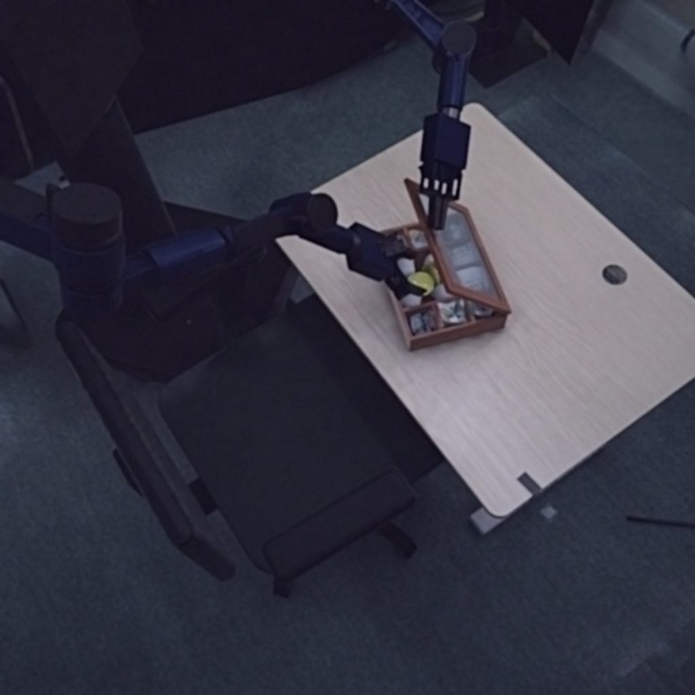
Q: Is it the case that point (x=82, y=65) lies farther from the camera than the office chair located at (x=326, y=480)? Format: JSON
A: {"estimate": false}
Q: Measured from the camera, is point (x=220, y=285) farther than point (x=265, y=301)? Format: JSON
A: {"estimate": false}
Q: Can you tell how far point (x=429, y=186) is from the camera in metres? Format: JSON
A: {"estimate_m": 1.2}
Q: the camera and point (x=573, y=343) more than 0.6 m apart? Format: JSON
A: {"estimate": true}
